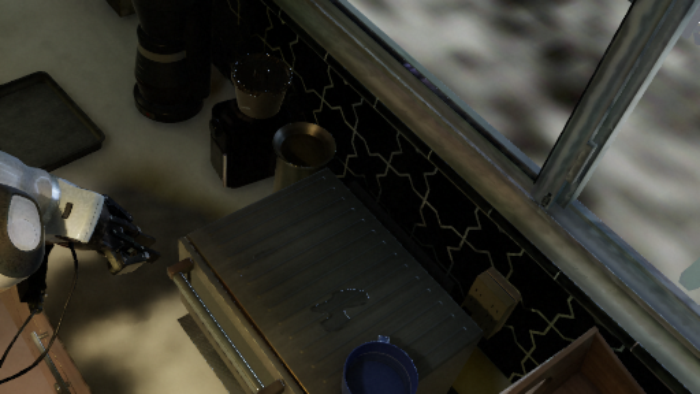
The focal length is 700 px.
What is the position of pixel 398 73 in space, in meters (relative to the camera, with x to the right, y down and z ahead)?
(0.094, -0.239, 1.346)

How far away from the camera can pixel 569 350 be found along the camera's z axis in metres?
0.974

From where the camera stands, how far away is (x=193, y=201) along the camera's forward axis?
4.956 ft

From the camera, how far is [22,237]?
0.787 metres

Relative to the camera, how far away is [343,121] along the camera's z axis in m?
1.438

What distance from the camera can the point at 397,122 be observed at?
1294 mm

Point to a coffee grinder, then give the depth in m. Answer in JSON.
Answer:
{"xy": [252, 108], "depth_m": 1.415}

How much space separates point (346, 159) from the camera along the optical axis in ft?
4.884

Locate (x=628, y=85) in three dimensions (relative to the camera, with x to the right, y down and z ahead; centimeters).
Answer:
(40.5, -16.2, 101.3)

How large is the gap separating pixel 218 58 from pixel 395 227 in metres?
0.782

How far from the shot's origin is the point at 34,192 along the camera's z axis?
0.854m

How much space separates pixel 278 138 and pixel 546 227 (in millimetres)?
569

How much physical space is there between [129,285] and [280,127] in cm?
43.4

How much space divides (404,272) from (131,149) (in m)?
0.753

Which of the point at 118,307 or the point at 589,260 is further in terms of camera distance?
the point at 118,307

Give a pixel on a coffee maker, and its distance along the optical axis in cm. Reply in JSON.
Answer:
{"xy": [186, 38], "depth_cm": 151.5}

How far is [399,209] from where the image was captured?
1.408m

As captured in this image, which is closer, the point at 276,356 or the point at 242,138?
the point at 276,356
